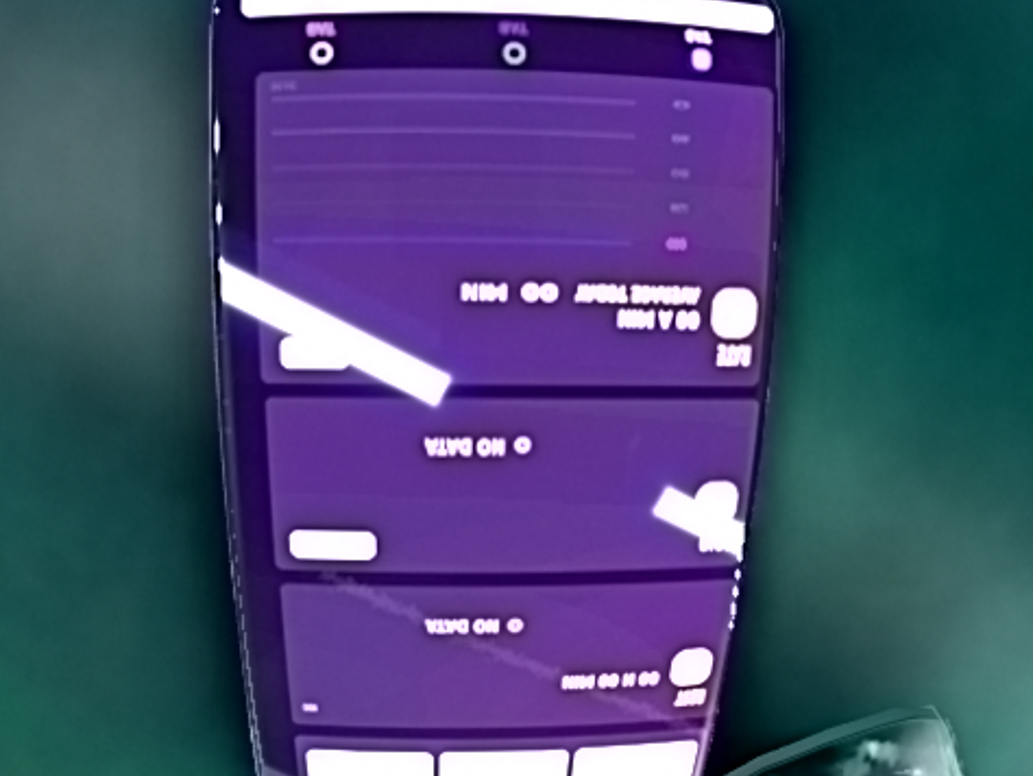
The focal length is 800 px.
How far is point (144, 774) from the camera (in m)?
0.133
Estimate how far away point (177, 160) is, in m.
0.105
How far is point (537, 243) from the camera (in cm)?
9.8
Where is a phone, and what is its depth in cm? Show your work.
Pixel: (489, 349)
Endpoints: (220, 444), (762, 444)
Size in pixels = 762 − 220 = 542 px
True size ≈ 7.4 cm
Distance from the camera = focal length × true size / size in pixels = 800 × 7.4 / 542 = 10.9 cm
